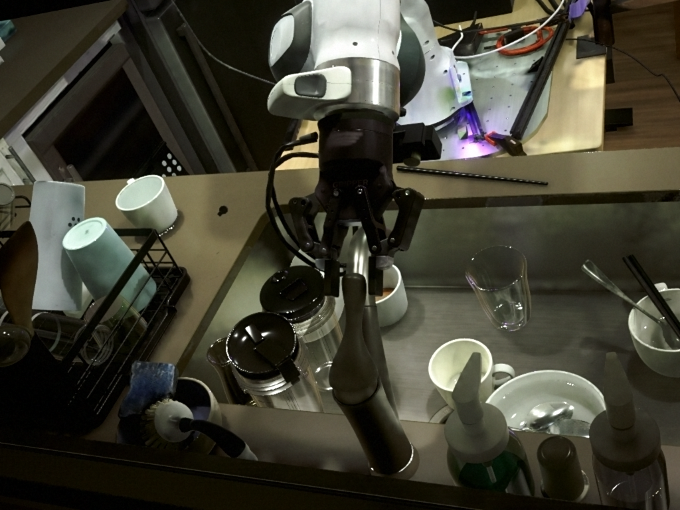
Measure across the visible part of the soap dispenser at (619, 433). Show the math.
Real size ≈ 5.8 cm
Edge pixels: (589, 437), (659, 428)
Apparent size = √((659 - 589)² + (437 - 428)²) = 71 px
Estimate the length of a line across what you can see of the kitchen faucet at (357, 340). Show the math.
Real size ≈ 11.9 cm
Edge pixels: (349, 404), (365, 282)
Apparent size = √((365 - 349)² + (404 - 282)²) = 123 px
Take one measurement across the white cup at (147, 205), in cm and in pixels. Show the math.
Real size ≈ 8.3 cm
Edge pixels: (125, 217), (170, 194)
Apparent size = √((170 - 125)² + (217 - 194)²) = 51 px
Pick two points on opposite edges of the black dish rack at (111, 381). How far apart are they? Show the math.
Real size ≈ 30.3 cm
Edge pixels: (29, 422), (168, 250)
Apparent size = √((168 - 29)² + (422 - 250)²) = 221 px
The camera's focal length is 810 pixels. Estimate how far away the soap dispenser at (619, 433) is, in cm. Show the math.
Distance from the camera = focal length × real size / apparent size = 810 × 5.8 / 71 = 66.2 cm
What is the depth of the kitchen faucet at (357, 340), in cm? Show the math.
Distance from the camera = focal length × real size / apparent size = 810 × 11.9 / 123 = 78.4 cm
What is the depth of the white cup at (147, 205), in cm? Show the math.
Distance from the camera = focal length × real size / apparent size = 810 × 8.3 / 51 = 131.8 cm
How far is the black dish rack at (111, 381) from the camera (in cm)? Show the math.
Distance from the camera = focal length × real size / apparent size = 810 × 30.3 / 221 = 111.1 cm
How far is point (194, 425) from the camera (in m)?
0.94
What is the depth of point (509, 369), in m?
1.10
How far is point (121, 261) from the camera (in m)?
1.17
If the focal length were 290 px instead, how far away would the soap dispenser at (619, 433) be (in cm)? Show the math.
Distance from the camera = focal length × real size / apparent size = 290 × 5.8 / 71 = 23.7 cm
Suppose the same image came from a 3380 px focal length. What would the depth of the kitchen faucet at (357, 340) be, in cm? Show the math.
Distance from the camera = focal length × real size / apparent size = 3380 × 11.9 / 123 = 327.0 cm
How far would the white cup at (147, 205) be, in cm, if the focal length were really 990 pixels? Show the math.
Distance from the camera = focal length × real size / apparent size = 990 × 8.3 / 51 = 161.1 cm
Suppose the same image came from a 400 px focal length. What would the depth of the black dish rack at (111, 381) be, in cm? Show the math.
Distance from the camera = focal length × real size / apparent size = 400 × 30.3 / 221 = 54.8 cm
